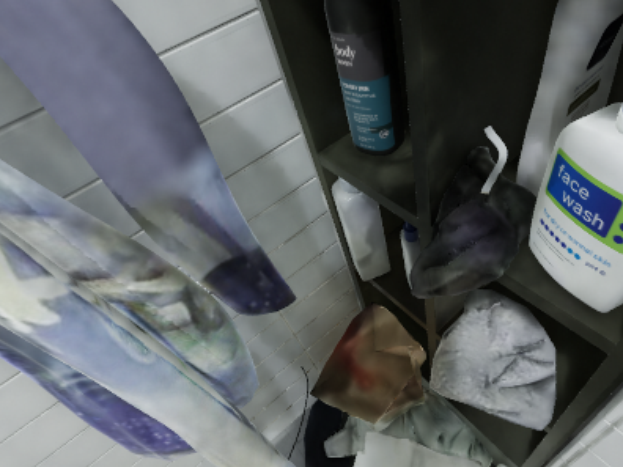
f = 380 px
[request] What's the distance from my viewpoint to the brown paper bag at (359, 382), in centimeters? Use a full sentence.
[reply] Seen from the camera, the brown paper bag at (359, 382) lies at a depth of 62.8 cm.
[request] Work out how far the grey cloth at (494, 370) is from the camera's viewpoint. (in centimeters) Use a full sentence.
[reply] From where the picture was taken, the grey cloth at (494, 370) is about 44.0 cm away.
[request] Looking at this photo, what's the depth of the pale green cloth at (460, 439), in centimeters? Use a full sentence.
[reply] The distance between the lens and the pale green cloth at (460, 439) is 69.4 cm.
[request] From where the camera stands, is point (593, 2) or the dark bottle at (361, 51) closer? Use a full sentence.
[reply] Of the dark bottle at (361, 51) and point (593, 2), the one nearer the lens is point (593, 2).
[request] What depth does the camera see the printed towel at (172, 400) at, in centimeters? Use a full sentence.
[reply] Looking through the camera, the printed towel at (172, 400) is about 34.7 cm away.
